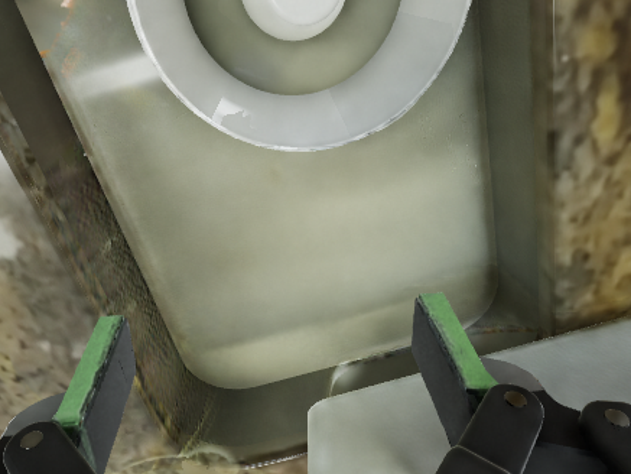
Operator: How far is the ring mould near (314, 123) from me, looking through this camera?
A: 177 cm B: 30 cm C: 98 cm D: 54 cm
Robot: B
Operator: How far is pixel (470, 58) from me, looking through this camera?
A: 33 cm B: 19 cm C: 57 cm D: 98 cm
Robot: A
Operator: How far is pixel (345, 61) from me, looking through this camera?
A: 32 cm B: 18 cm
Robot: A
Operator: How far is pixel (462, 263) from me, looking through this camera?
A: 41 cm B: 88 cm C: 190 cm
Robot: A
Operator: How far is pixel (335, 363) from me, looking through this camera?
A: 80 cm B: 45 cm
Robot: B
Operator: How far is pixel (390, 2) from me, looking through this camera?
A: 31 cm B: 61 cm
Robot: A
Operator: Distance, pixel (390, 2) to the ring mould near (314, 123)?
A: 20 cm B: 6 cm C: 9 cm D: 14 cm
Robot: C
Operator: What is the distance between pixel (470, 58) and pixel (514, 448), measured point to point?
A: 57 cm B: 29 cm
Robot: B
